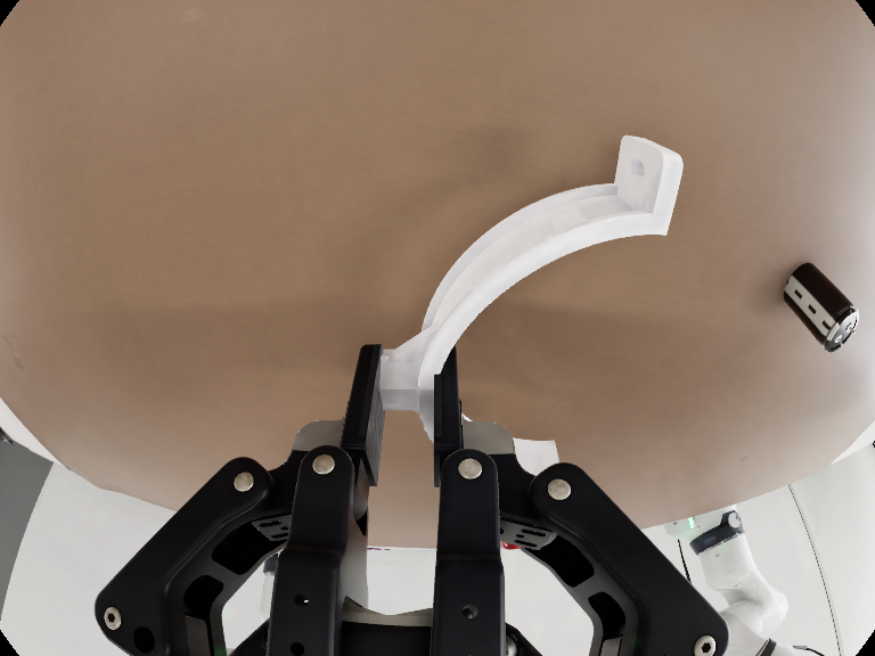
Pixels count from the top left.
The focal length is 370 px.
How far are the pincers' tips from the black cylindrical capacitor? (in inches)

8.1 inches

